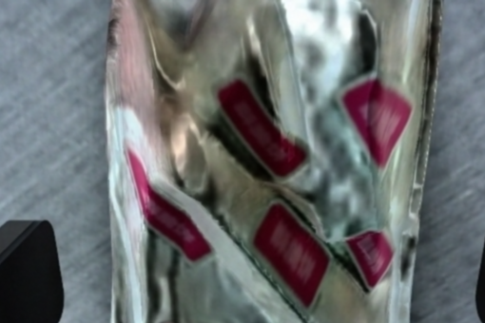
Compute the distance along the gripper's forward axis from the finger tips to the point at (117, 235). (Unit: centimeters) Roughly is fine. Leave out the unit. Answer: 3
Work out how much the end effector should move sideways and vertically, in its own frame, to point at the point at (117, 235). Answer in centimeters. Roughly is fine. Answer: 4 left, 1 down
